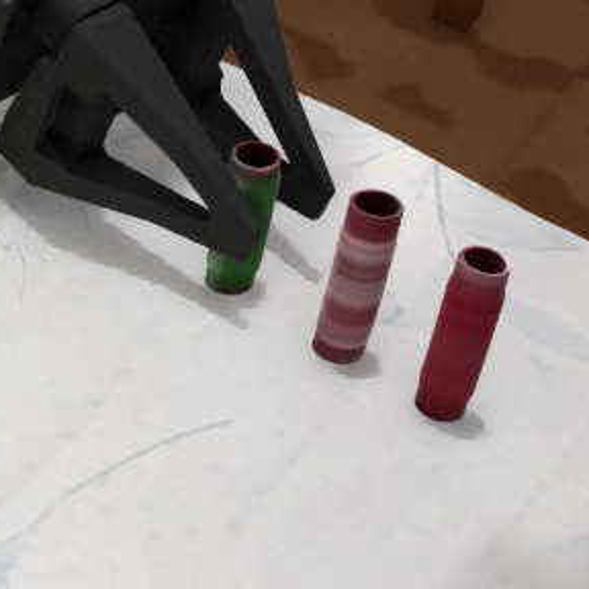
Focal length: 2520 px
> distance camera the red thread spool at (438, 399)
approx. 72.8 cm
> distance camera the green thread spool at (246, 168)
approx. 72.4 cm
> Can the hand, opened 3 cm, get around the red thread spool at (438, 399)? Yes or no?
yes
